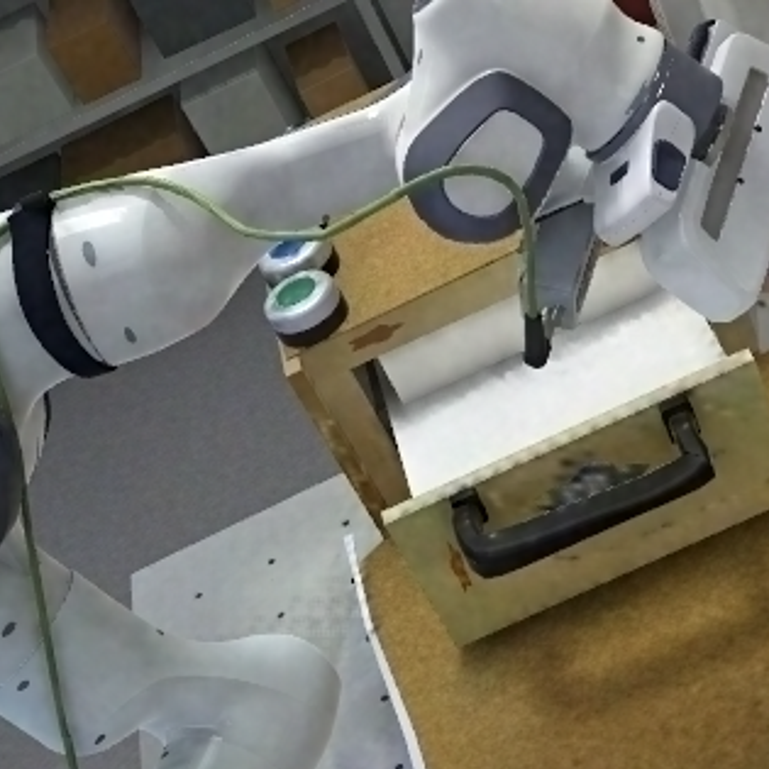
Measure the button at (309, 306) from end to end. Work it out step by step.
Actual size ≈ 7.0 cm
Edge pixels: (271, 326), (341, 291)
Size in the image = sqrt((341 - 271)^2 + (326 - 291)^2) = 78 px
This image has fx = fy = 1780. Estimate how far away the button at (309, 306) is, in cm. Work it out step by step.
Distance from the camera = focal length * actual size / size in the image = 1780 * 7.0 / 78 = 159.7 cm
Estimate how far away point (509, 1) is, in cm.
105.2
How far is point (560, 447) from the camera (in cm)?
145.6
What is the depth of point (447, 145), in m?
1.070
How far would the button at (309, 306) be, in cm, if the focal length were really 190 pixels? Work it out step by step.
Distance from the camera = focal length * actual size / size in the image = 190 * 7.0 / 78 = 17.1 cm
